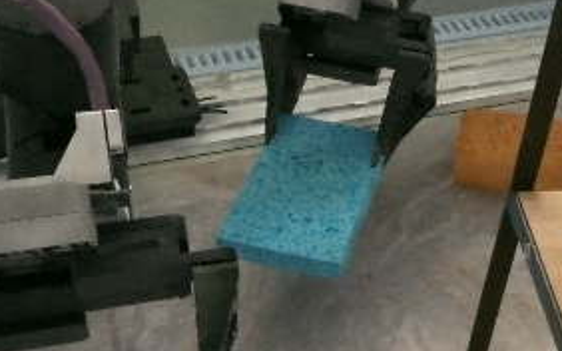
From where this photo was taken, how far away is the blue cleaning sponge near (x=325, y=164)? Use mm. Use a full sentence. Seen from the camera, the blue cleaning sponge near (x=325, y=164) lies at a depth of 610 millimetres.
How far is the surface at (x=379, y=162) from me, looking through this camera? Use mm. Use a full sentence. The surface at (x=379, y=162) sits 610 millimetres from the camera.
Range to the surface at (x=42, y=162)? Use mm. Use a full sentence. Judging by eye, the surface at (x=42, y=162) is 468 millimetres from the camera.
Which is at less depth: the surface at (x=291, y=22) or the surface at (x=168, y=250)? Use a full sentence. Of the surface at (x=291, y=22) and the surface at (x=168, y=250), the camera is closer to the surface at (x=168, y=250).
